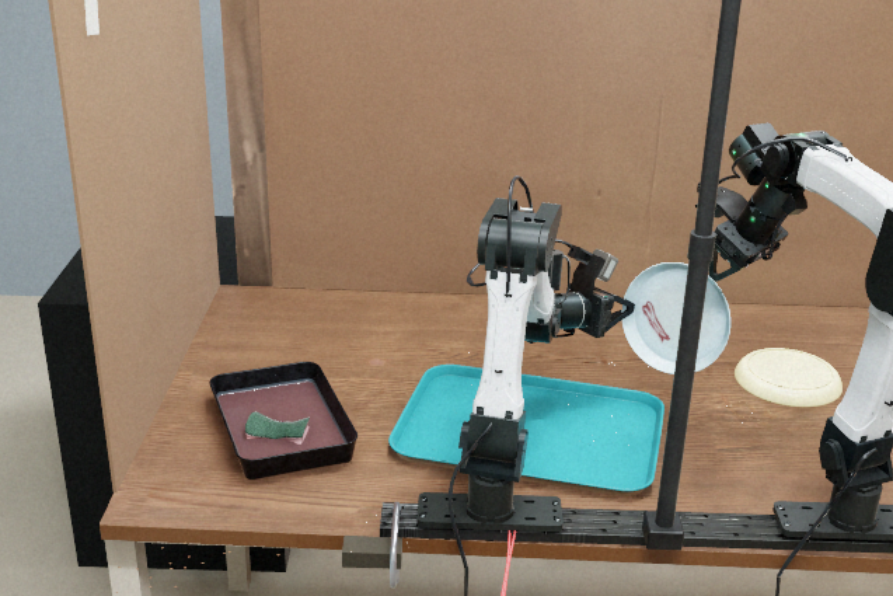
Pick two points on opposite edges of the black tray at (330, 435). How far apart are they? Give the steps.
True size ≈ 18.6 cm
Opposite edges: (225, 429), (343, 407)
Size in pixels = √((343 − 225)² + (429 − 407)²) = 120 px
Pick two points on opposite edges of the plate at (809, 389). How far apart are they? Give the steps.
True size ≈ 17.8 cm
Opposite edges: (736, 368), (842, 386)
Size in pixels = √((842 − 736)² + (386 − 368)²) = 108 px
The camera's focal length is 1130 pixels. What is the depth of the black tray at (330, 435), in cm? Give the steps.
Depth = focal length × true size / size in pixels = 1130 × 18.6 / 120 = 175.2 cm
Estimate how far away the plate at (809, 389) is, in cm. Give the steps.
Depth = focal length × true size / size in pixels = 1130 × 17.8 / 108 = 186.2 cm
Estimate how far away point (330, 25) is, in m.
2.02
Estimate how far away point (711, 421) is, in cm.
185.2
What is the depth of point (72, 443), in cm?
246.2
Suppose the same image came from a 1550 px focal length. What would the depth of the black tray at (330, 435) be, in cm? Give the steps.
Depth = focal length × true size / size in pixels = 1550 × 18.6 / 120 = 240.3 cm
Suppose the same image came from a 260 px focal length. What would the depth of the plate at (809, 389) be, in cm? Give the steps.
Depth = focal length × true size / size in pixels = 260 × 17.8 / 108 = 42.9 cm
